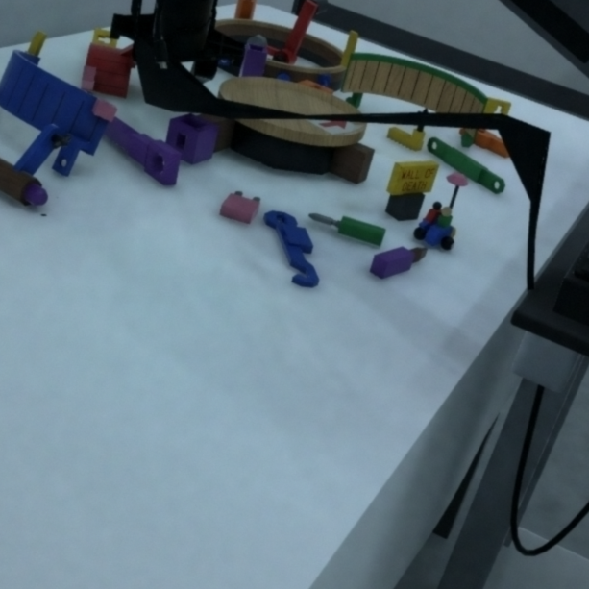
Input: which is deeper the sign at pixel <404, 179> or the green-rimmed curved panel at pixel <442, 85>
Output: The green-rimmed curved panel
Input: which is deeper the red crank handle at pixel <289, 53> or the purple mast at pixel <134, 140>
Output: The red crank handle
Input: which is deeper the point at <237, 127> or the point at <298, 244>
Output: The point at <237, 127>
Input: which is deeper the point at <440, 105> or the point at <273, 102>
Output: The point at <440, 105>
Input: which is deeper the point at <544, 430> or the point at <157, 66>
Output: The point at <157, 66>
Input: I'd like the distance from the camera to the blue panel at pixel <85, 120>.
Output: 98.8 centimeters
